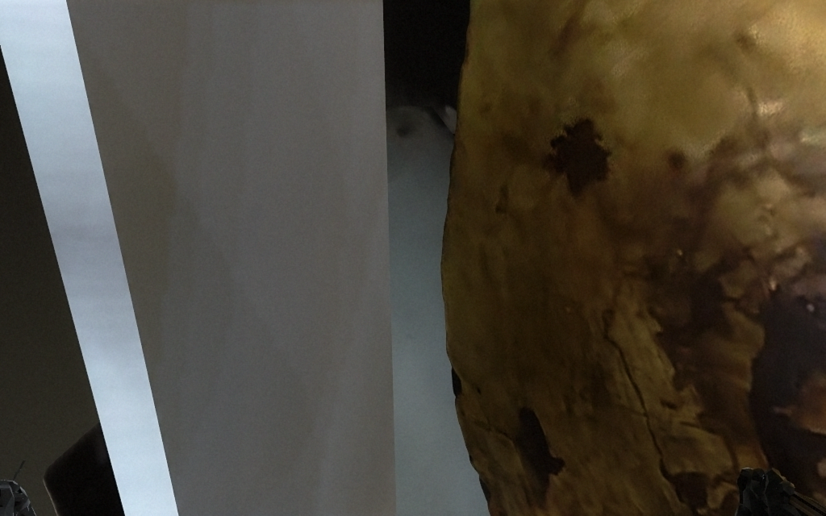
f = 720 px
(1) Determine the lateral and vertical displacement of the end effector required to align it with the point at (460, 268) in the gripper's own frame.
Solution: right by 5.3 cm / down by 16.6 cm
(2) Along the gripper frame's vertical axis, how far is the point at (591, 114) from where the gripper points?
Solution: down by 2.3 cm
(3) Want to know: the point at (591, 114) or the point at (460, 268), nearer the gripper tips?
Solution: the point at (591, 114)
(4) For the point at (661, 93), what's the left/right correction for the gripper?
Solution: right by 12.8 cm
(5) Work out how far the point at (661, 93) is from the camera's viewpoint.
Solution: roughly 33.7 cm
